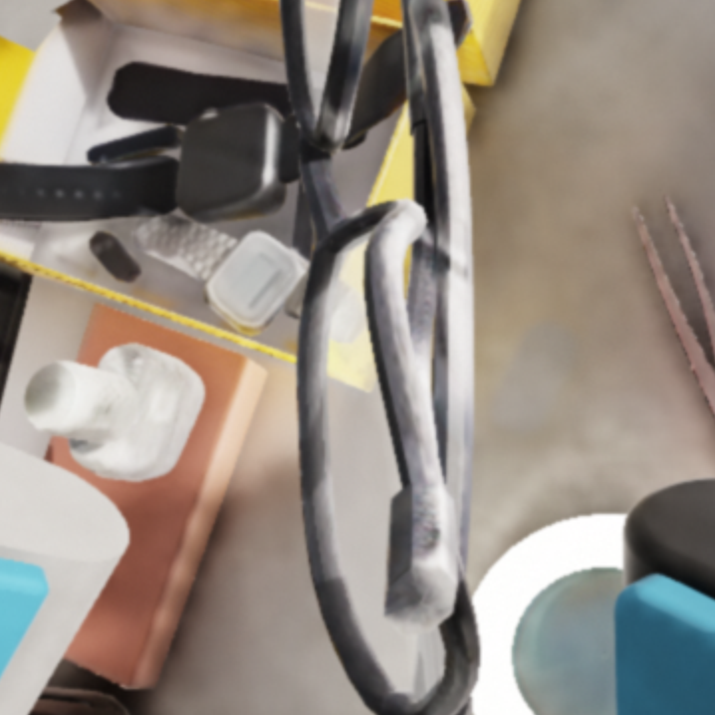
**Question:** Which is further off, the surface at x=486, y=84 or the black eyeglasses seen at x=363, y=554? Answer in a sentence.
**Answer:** Given the surface at x=486, y=84 and the black eyeglasses seen at x=363, y=554, the farther one from the lens is the surface at x=486, y=84.

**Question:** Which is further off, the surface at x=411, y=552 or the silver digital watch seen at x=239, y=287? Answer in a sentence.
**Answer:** Given the surface at x=411, y=552 and the silver digital watch seen at x=239, y=287, the farther one from the lens is the silver digital watch seen at x=239, y=287.

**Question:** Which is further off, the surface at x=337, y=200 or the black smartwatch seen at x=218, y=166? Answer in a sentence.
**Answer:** Given the surface at x=337, y=200 and the black smartwatch seen at x=218, y=166, the farther one from the lens is the black smartwatch seen at x=218, y=166.

